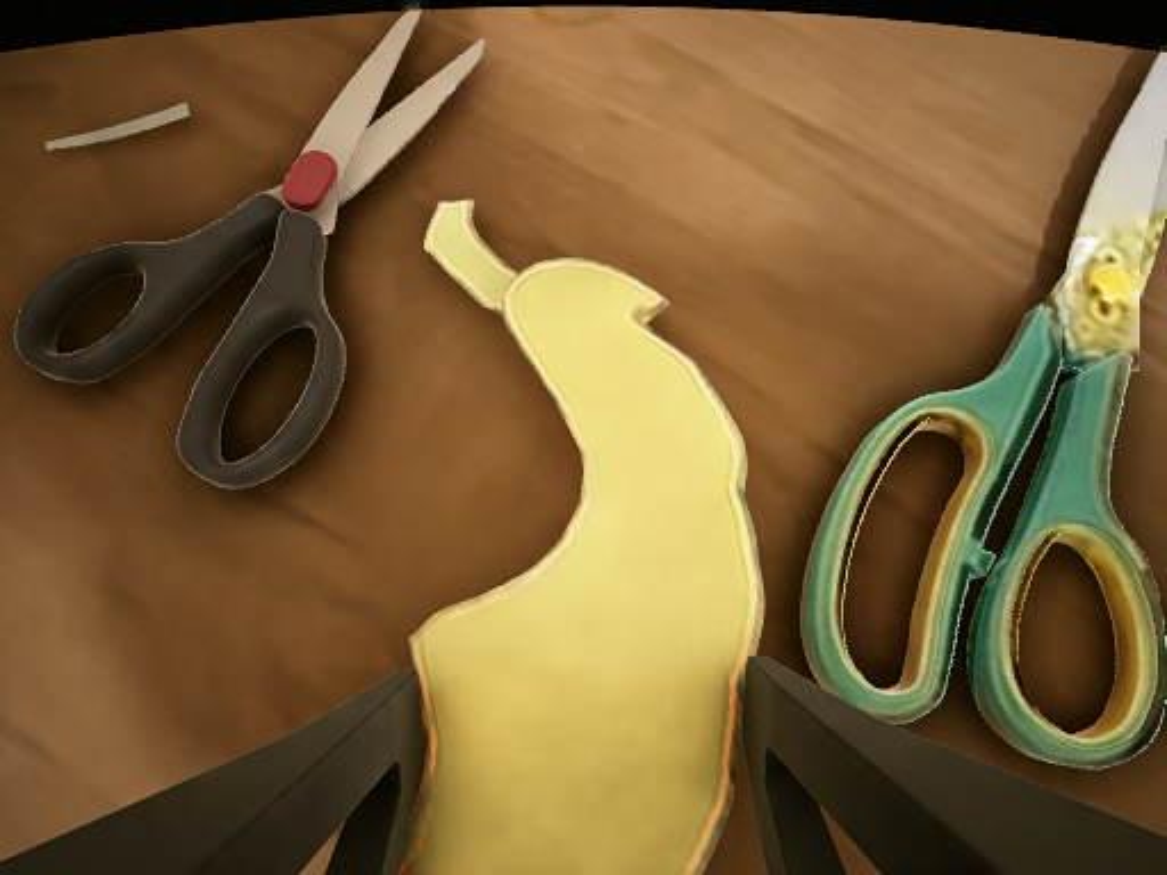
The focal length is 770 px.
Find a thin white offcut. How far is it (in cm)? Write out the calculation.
Pixel: (103, 135)
Edges: (48, 150), (189, 110)
Span in pixels = √((189 - 48)² + (150 - 110)²) = 147 px
Actual span ≈ 3.6 cm
Depth = focal length × actual span / span in pixels = 770 × 3.6 / 147 = 18.9 cm
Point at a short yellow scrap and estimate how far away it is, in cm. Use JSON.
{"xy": [475, 267], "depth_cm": 18.4}
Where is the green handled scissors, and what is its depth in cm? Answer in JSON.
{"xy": [1088, 324], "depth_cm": 17.6}
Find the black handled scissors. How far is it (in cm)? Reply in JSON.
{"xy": [329, 178], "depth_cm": 18.3}
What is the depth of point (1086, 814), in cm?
6.2
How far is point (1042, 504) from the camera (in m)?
0.161
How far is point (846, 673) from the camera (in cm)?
15.0
